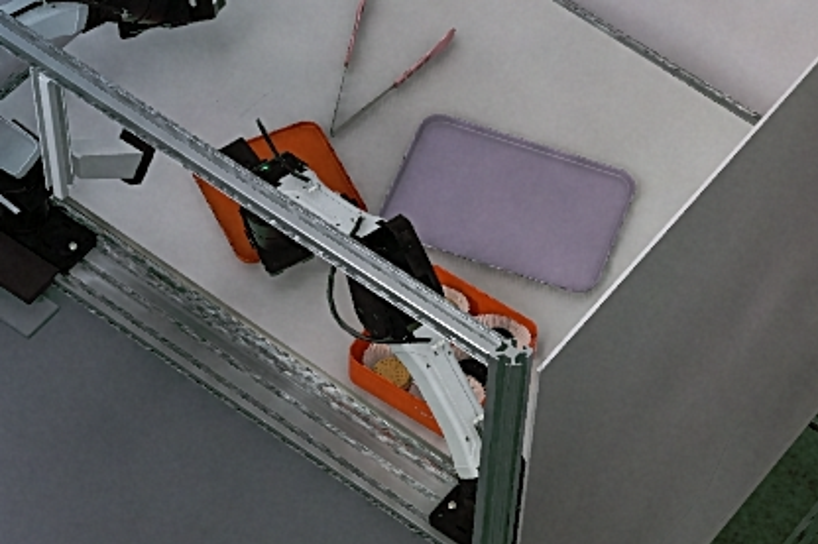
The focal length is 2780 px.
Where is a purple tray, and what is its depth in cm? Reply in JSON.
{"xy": [506, 222], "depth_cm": 378.4}
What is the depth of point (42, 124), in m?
2.772
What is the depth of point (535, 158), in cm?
385.0
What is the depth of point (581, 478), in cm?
288.8
